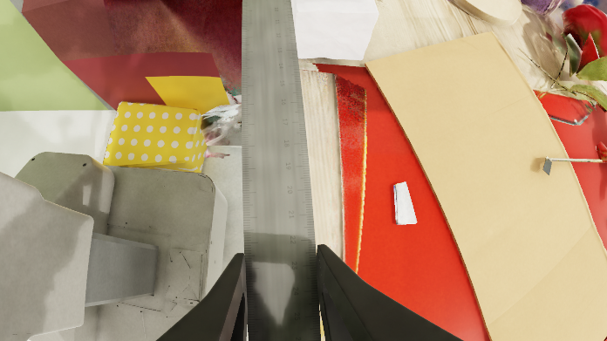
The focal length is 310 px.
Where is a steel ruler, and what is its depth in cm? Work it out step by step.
Location: (287, 248)
Edges: (242, 185), (310, 182)
Size in the image = √((310 − 242)² + (185 − 182)²) = 68 px
Real size ≈ 2.7 cm
Distance from the camera = focal length × real size ÷ size in the image = 310 × 2.7 ÷ 68 = 12.3 cm
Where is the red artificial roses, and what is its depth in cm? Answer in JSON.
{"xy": [588, 20], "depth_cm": 20.8}
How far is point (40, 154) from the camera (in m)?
0.642
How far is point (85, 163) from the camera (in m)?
0.623
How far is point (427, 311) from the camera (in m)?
0.168
